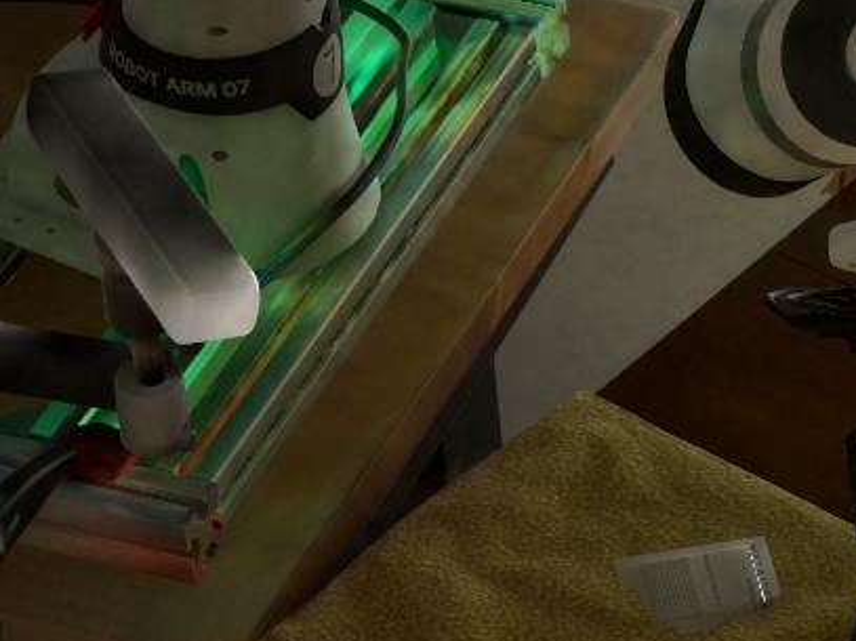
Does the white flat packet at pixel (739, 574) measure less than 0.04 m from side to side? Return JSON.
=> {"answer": false}
